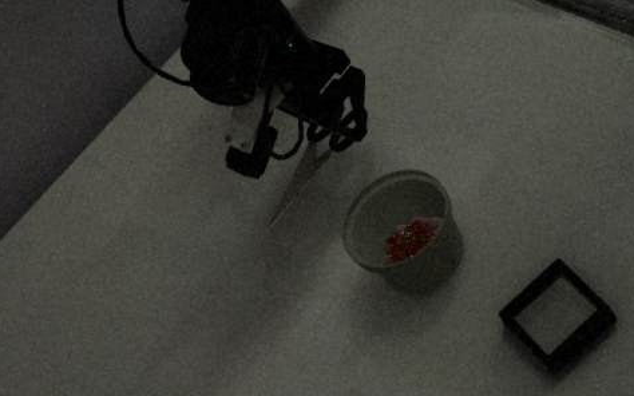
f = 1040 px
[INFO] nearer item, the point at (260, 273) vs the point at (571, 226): the point at (571, 226)
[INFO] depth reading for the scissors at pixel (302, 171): 103.7 cm
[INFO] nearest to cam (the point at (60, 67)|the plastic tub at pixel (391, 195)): the plastic tub at pixel (391, 195)
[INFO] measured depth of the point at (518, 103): 100.7 cm
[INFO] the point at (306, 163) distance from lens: 104.1 cm
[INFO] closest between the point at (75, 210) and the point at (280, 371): the point at (280, 371)
